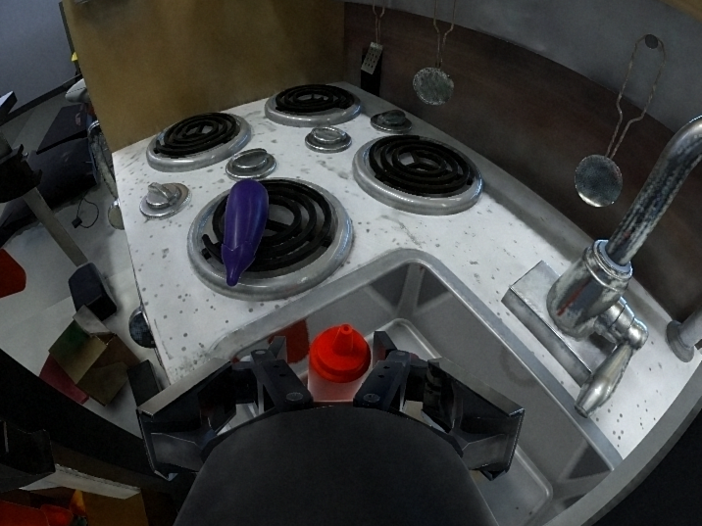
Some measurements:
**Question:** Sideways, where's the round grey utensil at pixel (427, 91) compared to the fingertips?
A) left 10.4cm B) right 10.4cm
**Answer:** B)

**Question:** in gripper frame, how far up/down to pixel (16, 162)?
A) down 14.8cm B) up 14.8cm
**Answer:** B)

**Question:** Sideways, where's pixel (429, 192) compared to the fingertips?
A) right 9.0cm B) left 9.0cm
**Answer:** A)

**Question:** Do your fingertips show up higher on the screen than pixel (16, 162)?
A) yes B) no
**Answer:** B)

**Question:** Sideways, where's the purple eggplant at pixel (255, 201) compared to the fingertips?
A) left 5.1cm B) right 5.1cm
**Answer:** A)

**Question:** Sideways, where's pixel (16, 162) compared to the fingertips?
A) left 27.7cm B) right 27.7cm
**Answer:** A)

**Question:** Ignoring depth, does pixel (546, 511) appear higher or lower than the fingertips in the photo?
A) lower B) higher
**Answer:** A)

